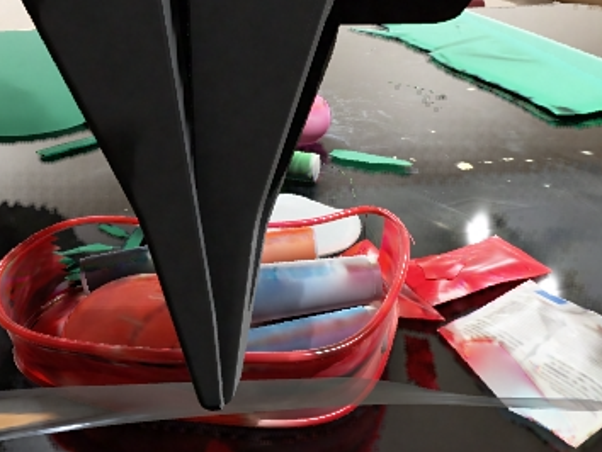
Q1. what is distance of the white thread spool located at (283,291) to the camera
(A) 42 cm
(B) 20 cm
(C) 87 cm
A1. B

Q2. depth check: pixel (305,332) beyond the large green fabric offcut located at (507,56)?
(A) No
(B) Yes
A2. A

Q3. depth check: pixel (565,294) vs pixel (560,143), which is farther
(A) pixel (565,294)
(B) pixel (560,143)
A3. B

Q4. What's the depth to pixel (33,196)?
(A) 33 cm
(B) 17 cm
(C) 63 cm
A4. A

